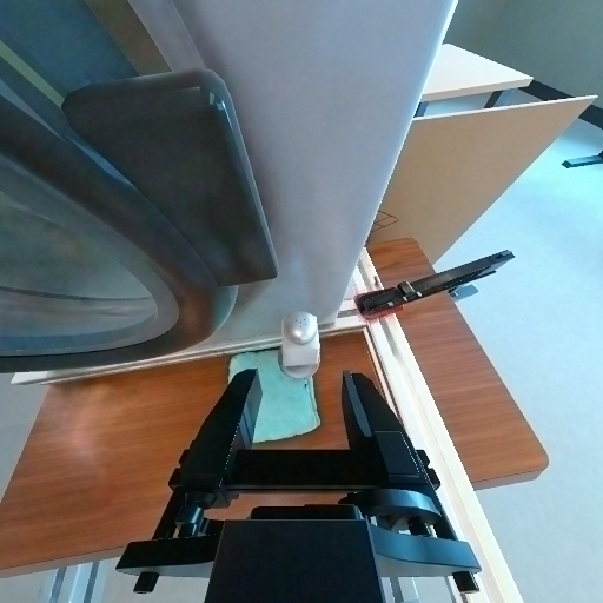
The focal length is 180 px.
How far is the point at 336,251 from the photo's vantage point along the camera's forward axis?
105 millimetres

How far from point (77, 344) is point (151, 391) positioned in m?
0.149

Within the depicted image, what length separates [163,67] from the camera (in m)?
0.115

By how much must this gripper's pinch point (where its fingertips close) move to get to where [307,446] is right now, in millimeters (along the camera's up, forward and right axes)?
(-121, 95, 8)

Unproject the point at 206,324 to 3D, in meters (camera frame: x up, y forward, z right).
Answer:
(-0.014, 0.108, -0.058)

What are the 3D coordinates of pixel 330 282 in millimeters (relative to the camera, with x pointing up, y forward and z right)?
(15, 135, 22)

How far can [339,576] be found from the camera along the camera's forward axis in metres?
0.028

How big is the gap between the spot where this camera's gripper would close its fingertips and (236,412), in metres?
0.043

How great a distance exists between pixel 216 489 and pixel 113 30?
0.239 m

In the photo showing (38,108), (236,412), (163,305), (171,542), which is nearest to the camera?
(38,108)

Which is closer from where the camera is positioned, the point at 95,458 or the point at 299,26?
the point at 299,26

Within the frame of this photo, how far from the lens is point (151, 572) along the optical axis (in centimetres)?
4.9

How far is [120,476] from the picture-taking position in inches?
7.94

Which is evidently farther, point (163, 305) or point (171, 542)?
point (163, 305)

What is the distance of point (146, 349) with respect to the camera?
141 millimetres

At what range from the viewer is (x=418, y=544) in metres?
0.047

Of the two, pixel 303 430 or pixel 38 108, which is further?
pixel 303 430

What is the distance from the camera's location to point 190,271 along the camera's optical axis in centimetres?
6.4

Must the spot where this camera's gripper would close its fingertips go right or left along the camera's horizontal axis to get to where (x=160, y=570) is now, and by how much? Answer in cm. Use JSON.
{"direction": "left", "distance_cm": 3.8}

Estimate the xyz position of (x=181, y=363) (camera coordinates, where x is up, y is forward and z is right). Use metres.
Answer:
(-0.090, 0.255, -0.174)

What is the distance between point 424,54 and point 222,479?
0.458ft

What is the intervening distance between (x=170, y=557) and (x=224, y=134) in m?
0.104

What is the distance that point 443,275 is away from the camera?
213 mm

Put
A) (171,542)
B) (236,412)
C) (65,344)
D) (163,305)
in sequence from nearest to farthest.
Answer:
(171,542) < (236,412) < (163,305) < (65,344)

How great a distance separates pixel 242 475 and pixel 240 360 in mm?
178

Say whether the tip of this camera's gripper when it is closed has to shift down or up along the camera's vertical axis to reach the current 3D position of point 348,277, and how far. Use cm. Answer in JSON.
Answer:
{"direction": "up", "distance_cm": 6.7}

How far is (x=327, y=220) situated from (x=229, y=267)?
0.168 feet
